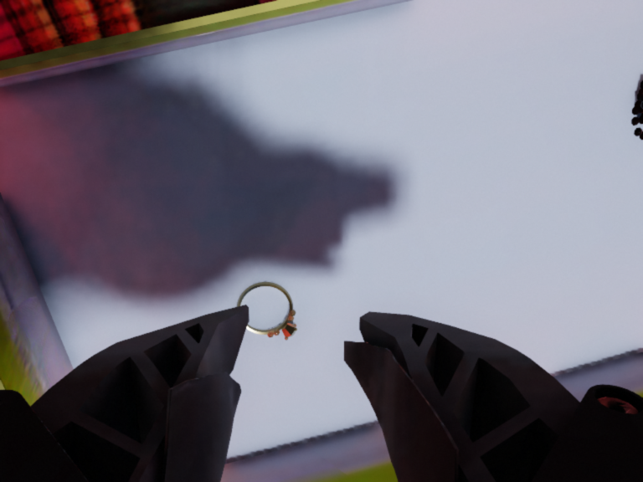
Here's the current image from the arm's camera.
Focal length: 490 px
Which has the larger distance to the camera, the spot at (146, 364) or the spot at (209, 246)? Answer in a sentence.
The farther one is the spot at (209, 246).
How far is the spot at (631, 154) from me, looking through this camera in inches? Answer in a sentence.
I'd say 6.9 in.
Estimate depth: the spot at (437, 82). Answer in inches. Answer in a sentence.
It's 6.2 in away.
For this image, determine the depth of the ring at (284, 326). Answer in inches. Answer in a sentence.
It's about 6.8 in away.
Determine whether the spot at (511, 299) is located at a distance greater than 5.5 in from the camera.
yep
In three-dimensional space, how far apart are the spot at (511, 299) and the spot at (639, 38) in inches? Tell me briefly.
Roughly 3.9 in in a straight line.
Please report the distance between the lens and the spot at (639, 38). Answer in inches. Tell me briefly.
Around 6.4 in.
